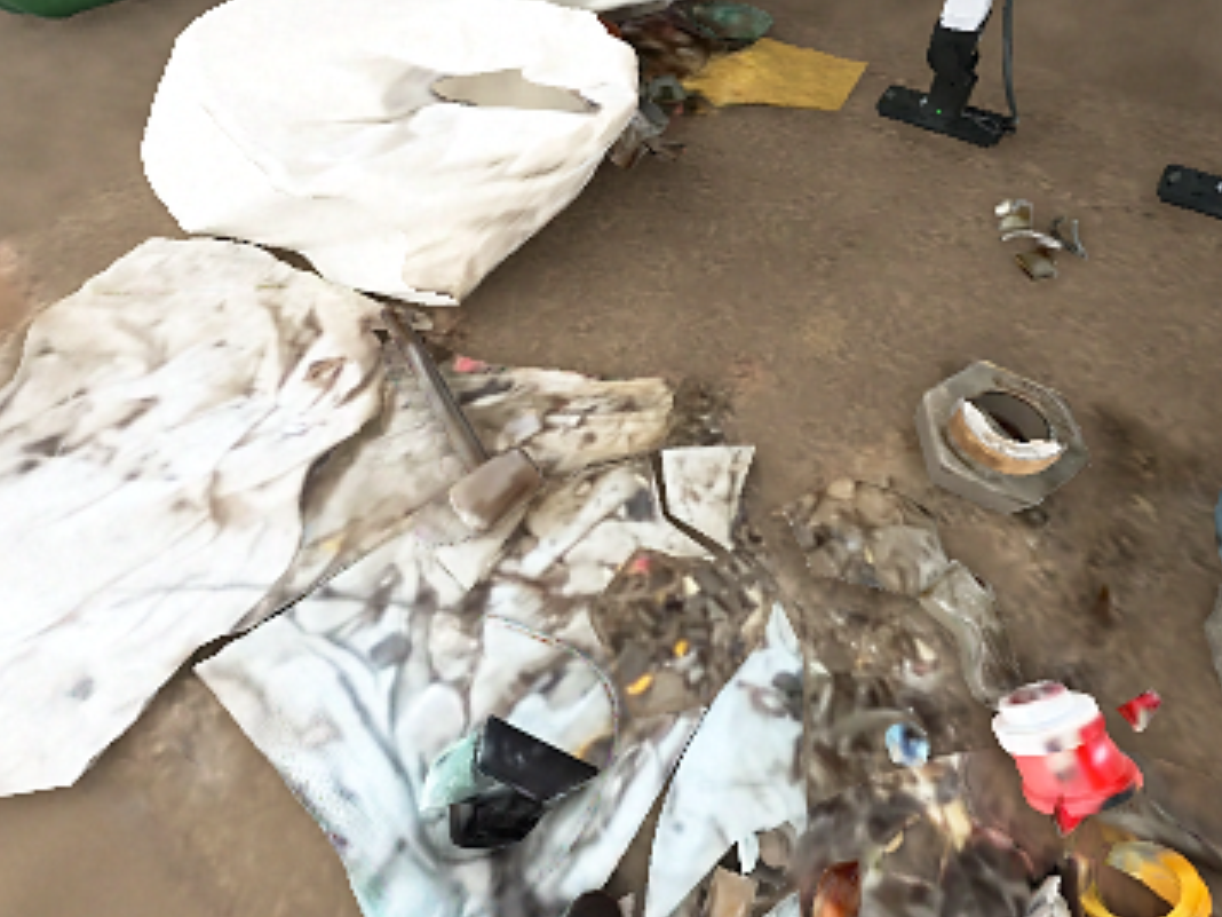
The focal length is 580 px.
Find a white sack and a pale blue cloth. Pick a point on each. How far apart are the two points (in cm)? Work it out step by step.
White sack: pixel (417, 183), depth ≈ 66.0 cm
Pale blue cloth: pixel (375, 681), depth ≈ 53.6 cm
Difference in the image plane ≈ 50.5 cm
Depth difference = 66.0 − 53.6 = 12.4 cm
Distance = √(difference in the image plane² + depth difference²) = √(50.5² + 12.4²) = 52.0 cm
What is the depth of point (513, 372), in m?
0.723
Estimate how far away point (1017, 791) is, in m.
0.467
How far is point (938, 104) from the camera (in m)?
0.906
